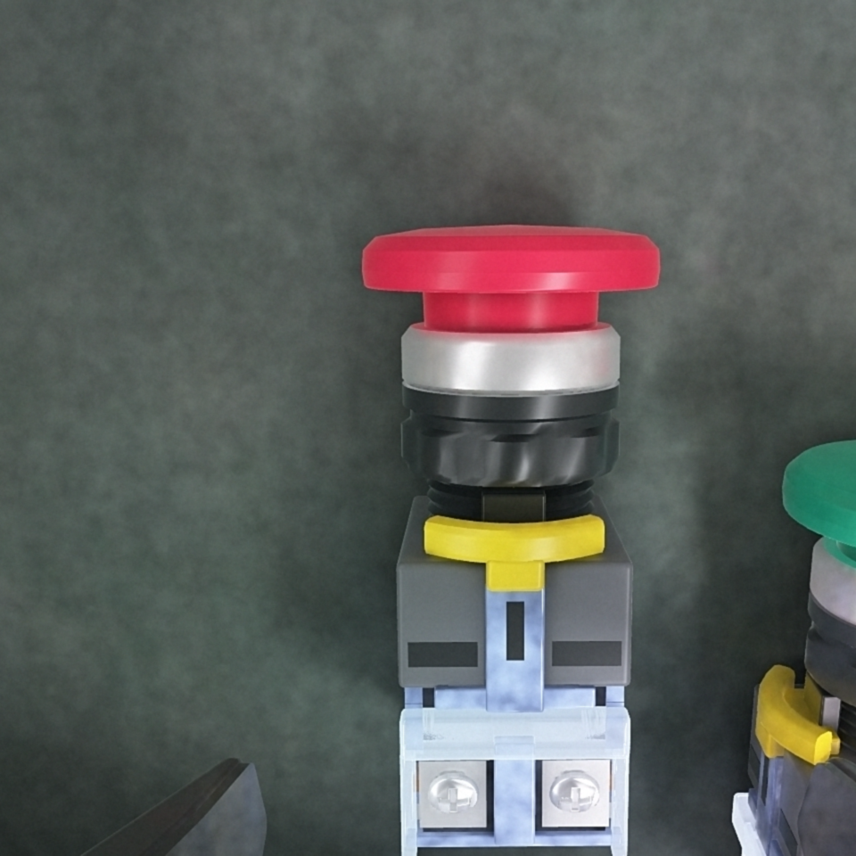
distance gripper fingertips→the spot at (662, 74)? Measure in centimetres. 10.4cm.
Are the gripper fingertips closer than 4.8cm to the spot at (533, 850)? No.
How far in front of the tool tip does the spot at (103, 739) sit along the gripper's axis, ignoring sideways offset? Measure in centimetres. 4.4cm.
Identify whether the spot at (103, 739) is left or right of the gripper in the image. Left.
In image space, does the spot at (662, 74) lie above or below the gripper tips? Above.
